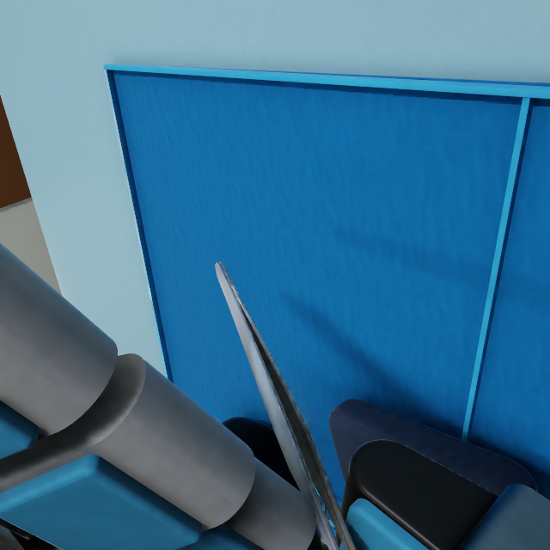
Can you tell me whether point <187, 2> or the tweezers at <287, 428> is closer to the camera? It's the tweezers at <287, 428>.
How far does point <534, 536> lie from the point of view of this shot (cm)? Point <534, 536> sits about 9.6 centimetres away.
What distance separates the tweezers at <287, 428> from point <280, 407> (cm)? Approximately 0.6 centimetres.
Does the gap between the lens and point <207, 387> exceed 80 centimetres? True or false? False
is point <280, 407> behind point <183, 190> depth-wise
True or false? False
